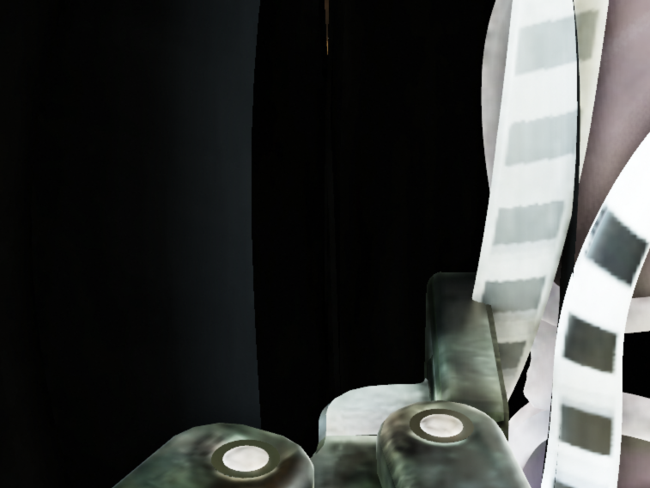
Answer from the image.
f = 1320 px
How much farther off is the surface at (x=264, y=405) than the surface at (x=539, y=216)? -> 2.6 cm.
I'm wondering how far the surface at (x=160, y=425) is from the surface at (x=604, y=88). -> 6.1 cm.
How far is the surface at (x=427, y=307) from where the picture was taken? -> 16.3 cm.
At what distance from the camera does the surface at (x=48, y=322) appear? -> 14.8 cm.
What is the distance between the camera and the surface at (x=8, y=274)? -> 15.3 cm.
Give an estimate of the distance between the surface at (x=539, y=216) and the surface at (x=48, y=322). -> 5.6 cm.
How much distance separates the camera from the surface at (x=160, y=425)? -> 14.3 cm.
